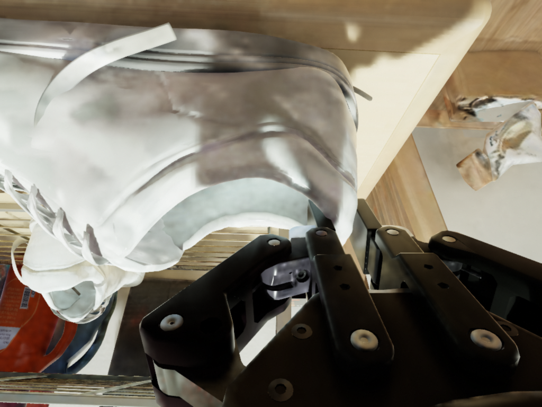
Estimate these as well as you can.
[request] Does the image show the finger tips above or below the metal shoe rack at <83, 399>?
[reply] The finger tips appear above the metal shoe rack at <83, 399> in the image.
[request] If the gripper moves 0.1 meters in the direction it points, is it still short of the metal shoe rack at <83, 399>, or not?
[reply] No
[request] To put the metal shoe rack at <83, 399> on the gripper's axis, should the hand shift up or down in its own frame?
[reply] Move the gripper down.
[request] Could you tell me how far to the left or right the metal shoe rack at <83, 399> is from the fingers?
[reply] My estimate is 8.3 inches left.
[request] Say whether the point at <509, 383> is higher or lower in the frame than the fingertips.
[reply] The point at <509, 383> is lower in the frame.
